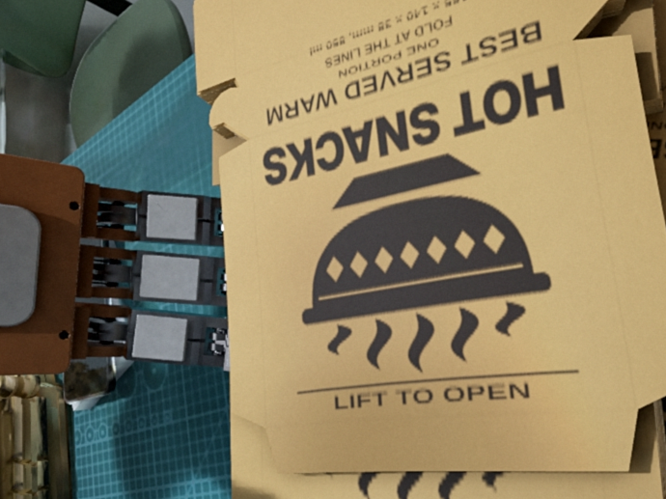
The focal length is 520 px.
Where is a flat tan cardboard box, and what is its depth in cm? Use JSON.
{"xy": [500, 180], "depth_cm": 21.9}
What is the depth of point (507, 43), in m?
0.224
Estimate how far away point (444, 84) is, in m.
0.233
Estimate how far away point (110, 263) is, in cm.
32.6
